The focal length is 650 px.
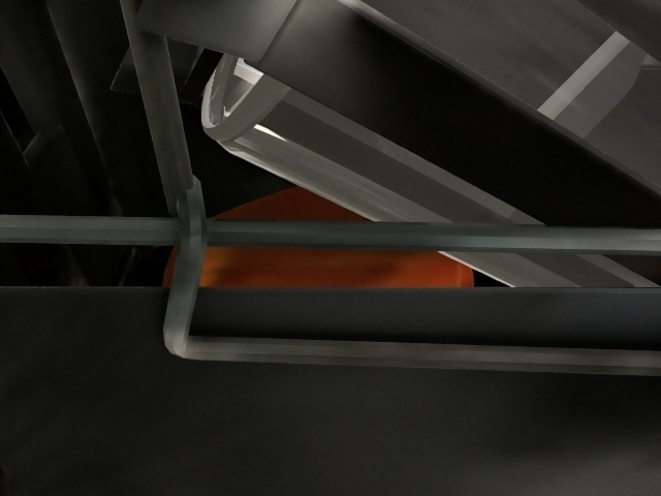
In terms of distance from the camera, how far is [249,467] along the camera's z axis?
14.0 centimetres

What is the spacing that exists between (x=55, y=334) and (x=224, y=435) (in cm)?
3.9

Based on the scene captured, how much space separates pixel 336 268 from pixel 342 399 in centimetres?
4.6

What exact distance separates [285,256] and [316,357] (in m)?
0.06

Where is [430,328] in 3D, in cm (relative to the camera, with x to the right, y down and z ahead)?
(1.6, 1.3, 10.8)

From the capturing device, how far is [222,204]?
151 millimetres

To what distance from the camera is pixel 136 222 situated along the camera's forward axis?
0.10 m

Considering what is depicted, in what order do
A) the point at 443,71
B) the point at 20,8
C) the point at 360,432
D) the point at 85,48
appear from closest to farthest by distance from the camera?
the point at 443,71 < the point at 360,432 < the point at 85,48 < the point at 20,8

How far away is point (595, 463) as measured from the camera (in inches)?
5.18

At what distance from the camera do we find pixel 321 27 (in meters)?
0.07

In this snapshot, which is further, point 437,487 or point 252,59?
point 437,487

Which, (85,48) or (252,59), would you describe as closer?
(252,59)

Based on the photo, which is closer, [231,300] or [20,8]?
[231,300]

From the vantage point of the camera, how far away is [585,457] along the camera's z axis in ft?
0.43

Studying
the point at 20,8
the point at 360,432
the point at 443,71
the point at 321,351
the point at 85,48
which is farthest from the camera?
the point at 20,8

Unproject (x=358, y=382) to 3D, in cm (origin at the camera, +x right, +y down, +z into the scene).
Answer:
(0.5, 2.4, 11.9)

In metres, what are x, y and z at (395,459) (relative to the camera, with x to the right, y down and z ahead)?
(0.013, 0.043, 0.135)

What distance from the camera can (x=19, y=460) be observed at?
0.14 metres

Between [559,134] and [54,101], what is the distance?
16.7cm

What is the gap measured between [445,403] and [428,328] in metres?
0.02

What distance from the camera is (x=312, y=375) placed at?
118 millimetres

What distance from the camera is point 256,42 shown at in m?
0.07

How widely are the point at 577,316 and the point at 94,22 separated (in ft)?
0.42
